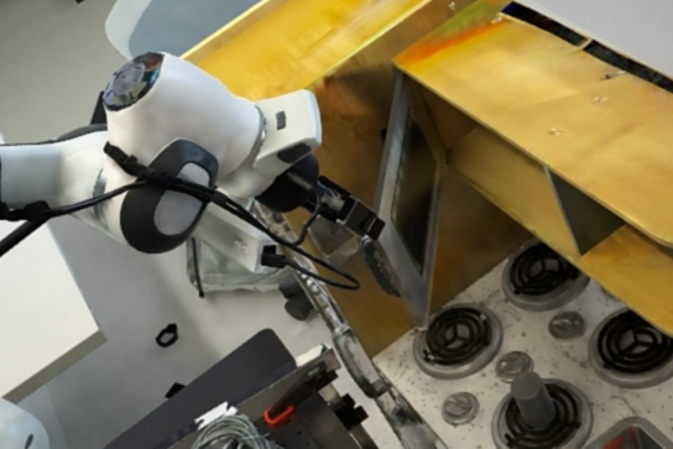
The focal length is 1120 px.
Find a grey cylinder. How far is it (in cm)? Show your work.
Pixel: (542, 405)
Endpoints: (520, 373), (545, 425)
Size in the image = √((545 - 520)² + (425 - 373)²) = 58 px
Real size ≈ 7.3 cm
Distance = focal length · real size / size in the image = 1120 · 7.3 / 58 = 141.0 cm
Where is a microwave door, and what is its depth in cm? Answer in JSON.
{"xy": [420, 197], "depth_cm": 142.5}
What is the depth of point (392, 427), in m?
2.164
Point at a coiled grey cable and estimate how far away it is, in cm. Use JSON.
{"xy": [254, 436], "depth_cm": 141.1}
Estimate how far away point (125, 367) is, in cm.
277.2
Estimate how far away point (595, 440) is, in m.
1.422
